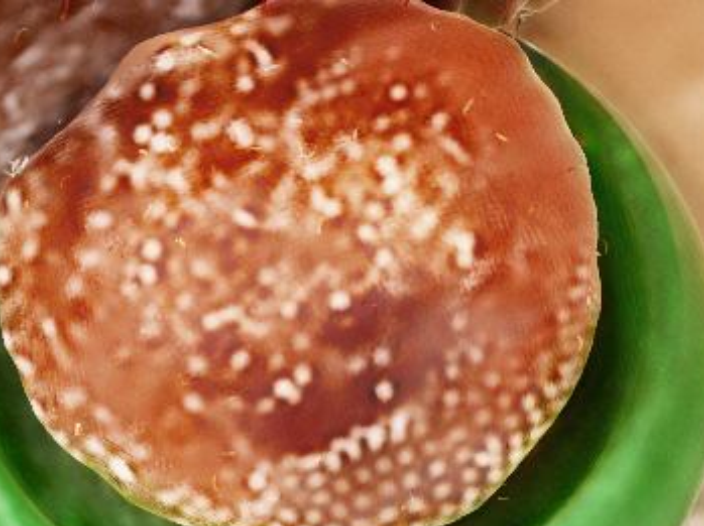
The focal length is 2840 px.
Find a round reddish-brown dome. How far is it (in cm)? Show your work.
Pixel: (319, 230)
Edges: (20, 376), (590, 186)
Apparent size = sqrt((590 - 20)^2 + (376 - 186)^2) = 601 px
Actual size ≈ 8.8 cm
Distance from the camera = focal length * actual size / apparent size = 2840 * 8.8 / 601 = 41.6 cm
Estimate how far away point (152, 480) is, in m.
0.41
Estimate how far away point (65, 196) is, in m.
0.41
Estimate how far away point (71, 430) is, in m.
0.41
